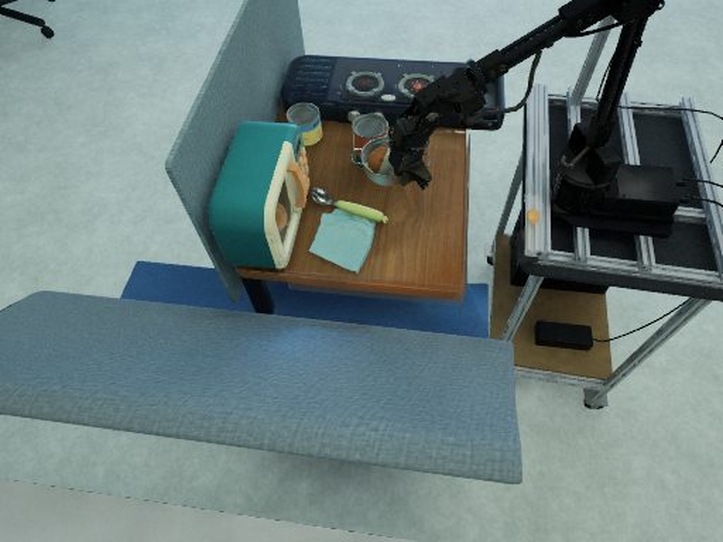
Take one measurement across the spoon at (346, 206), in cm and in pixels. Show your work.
Real size ≈ 15.5 cm
Endpoints: (310, 192), (386, 222)
Apparent size = √((386 − 310)² + (222 − 192)²) = 82 px
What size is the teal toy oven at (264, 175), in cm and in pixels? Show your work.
Real size ≈ 24.5 cm
Endpoints: (239, 265), (280, 122)
Apparent size = √((280 − 239)² + (265 − 122)²) = 149 px
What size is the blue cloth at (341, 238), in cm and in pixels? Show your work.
Real size ≈ 10.4 cm
Endpoints: (317, 230), (371, 249)
Apparent size = √((371 − 317)² + (249 − 230)²) = 57 px
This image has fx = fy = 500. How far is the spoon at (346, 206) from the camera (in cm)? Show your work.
Depth = focal length × real size ÷ apparent size = 500 × 15.5 ÷ 82 = 94.5 cm
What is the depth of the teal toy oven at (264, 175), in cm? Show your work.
Depth = focal length × real size ÷ apparent size = 500 × 24.5 ÷ 149 = 82.2 cm
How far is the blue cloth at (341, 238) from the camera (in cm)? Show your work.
Depth = focal length × real size ÷ apparent size = 500 × 10.4 ÷ 57 = 91.2 cm
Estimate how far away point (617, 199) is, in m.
0.837
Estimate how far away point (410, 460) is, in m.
0.513
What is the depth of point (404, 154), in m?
0.721
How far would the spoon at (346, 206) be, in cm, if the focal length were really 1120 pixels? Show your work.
Depth = focal length × real size ÷ apparent size = 1120 × 15.5 ÷ 82 = 211.7 cm
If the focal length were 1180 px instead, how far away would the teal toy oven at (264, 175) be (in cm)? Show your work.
Depth = focal length × real size ÷ apparent size = 1180 × 24.5 ÷ 149 = 194.0 cm
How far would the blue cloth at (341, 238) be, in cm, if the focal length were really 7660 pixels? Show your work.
Depth = focal length × real size ÷ apparent size = 7660 × 10.4 ÷ 57 = 1397.6 cm
